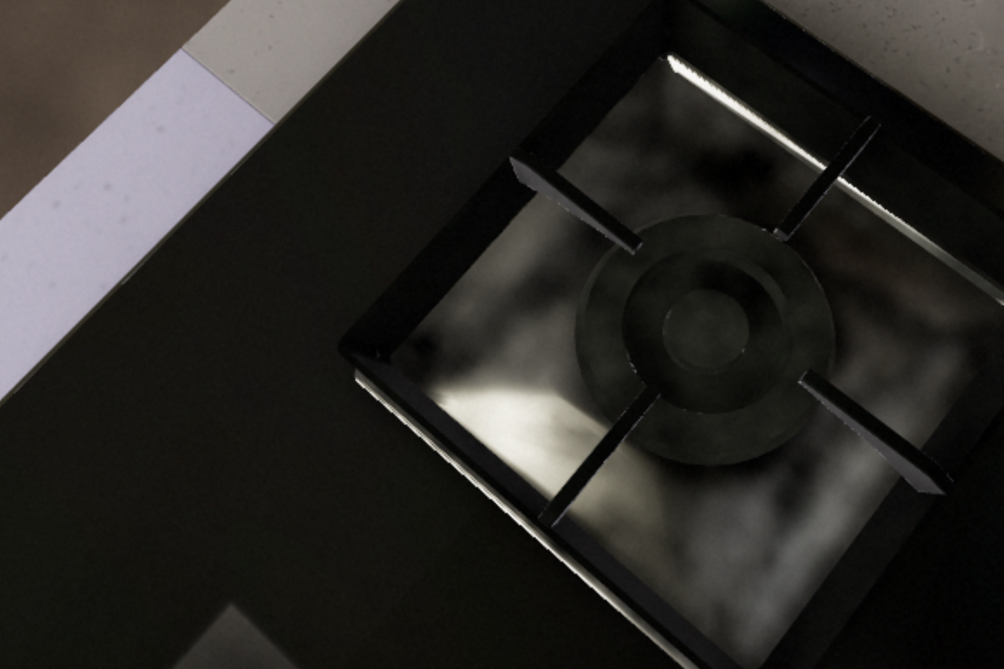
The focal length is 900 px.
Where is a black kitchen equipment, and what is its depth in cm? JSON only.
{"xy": [680, 30], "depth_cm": 41.0}
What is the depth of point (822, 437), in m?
0.39
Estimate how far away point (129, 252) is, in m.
0.45
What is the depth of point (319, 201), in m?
0.44
